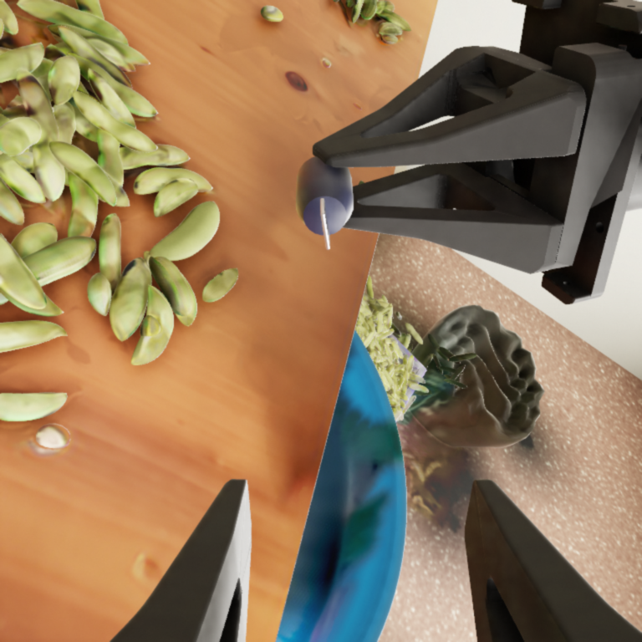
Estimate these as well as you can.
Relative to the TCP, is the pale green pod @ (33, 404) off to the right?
no
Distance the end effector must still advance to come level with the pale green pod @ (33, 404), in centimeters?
10.4 centimeters
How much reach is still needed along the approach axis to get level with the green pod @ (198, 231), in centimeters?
20.2 centimeters
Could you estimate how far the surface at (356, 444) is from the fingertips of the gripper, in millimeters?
445 millimeters
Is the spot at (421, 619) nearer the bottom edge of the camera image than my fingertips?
yes
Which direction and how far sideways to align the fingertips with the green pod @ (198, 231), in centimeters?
6.3 centimeters left
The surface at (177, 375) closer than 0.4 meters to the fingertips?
yes
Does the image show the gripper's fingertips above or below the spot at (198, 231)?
below
